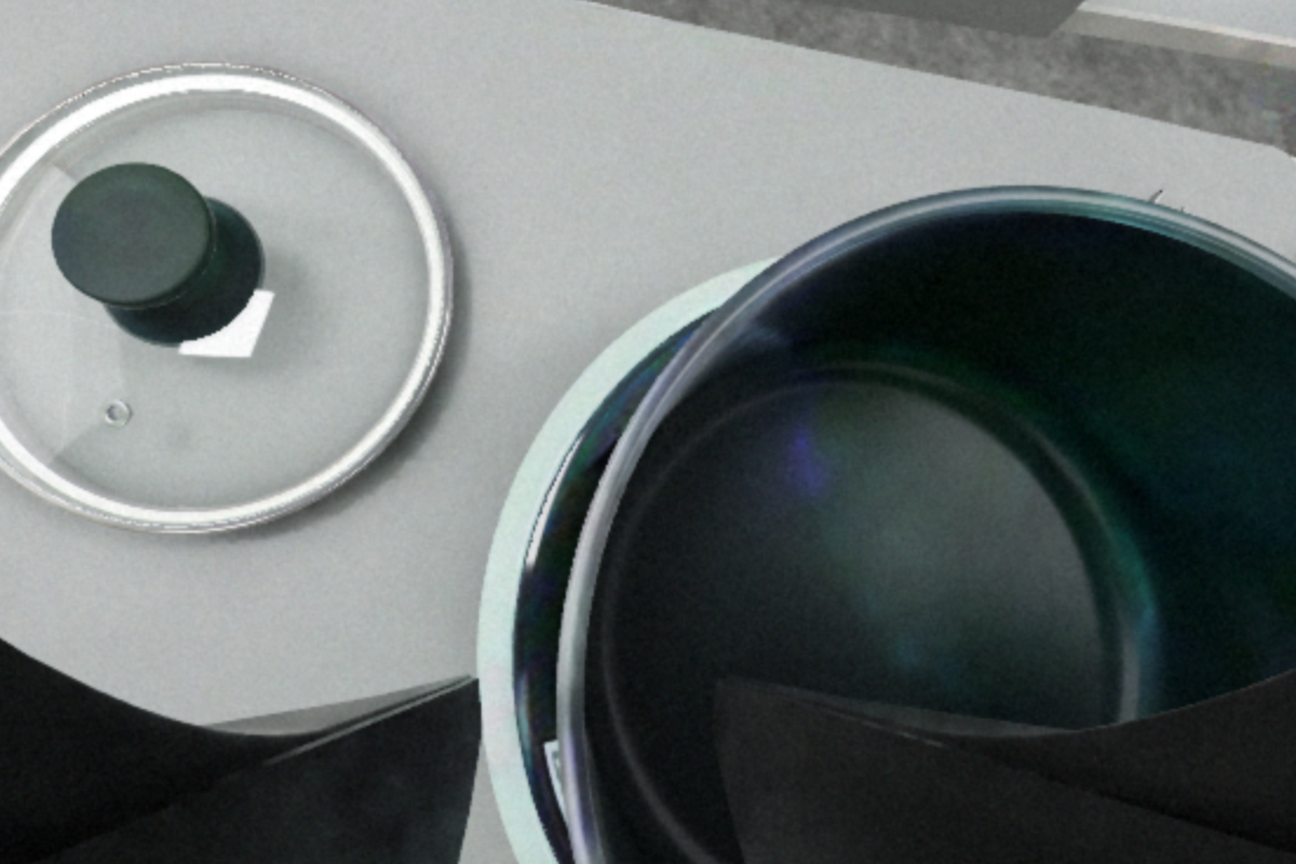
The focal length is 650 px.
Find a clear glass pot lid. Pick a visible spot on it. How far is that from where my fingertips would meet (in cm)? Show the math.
Where the fingertips would meet: at (597, 701), depth ≈ 10.6 cm
Clear glass pot lid: at (240, 252), depth ≈ 23.9 cm
Forward = object depth − fingertip depth = 23.9 − 10.6 = 13.3 cm
Right of the fingertips ≈ -12.8 cm
Down from the fingertips ≈ -10.7 cm
Total distance = √(forward² + right² + down²) = √(13.3² + (-12.8)² + (-10.7)²) = 21.3 cm
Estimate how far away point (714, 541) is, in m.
0.199
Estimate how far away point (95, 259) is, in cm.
20.7
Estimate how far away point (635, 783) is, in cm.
18.4
